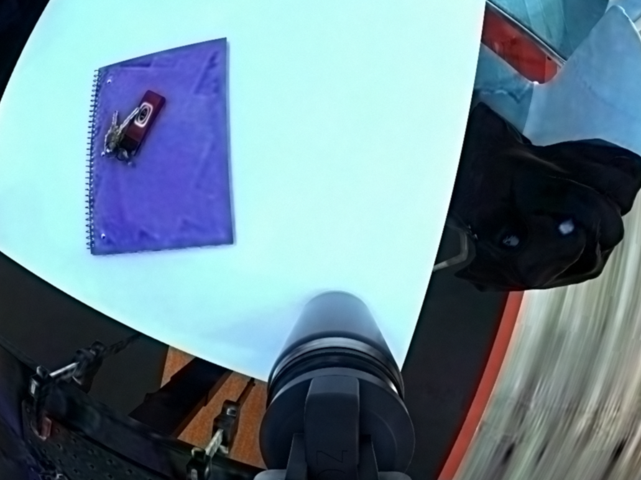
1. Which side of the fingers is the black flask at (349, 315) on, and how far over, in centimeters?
1.1 to the right
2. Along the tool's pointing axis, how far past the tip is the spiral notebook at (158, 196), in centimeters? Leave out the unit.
25.3
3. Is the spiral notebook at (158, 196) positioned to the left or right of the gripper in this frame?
left
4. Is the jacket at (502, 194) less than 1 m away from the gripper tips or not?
yep
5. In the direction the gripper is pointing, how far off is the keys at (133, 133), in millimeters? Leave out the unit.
244
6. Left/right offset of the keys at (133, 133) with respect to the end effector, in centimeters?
25.4 to the left
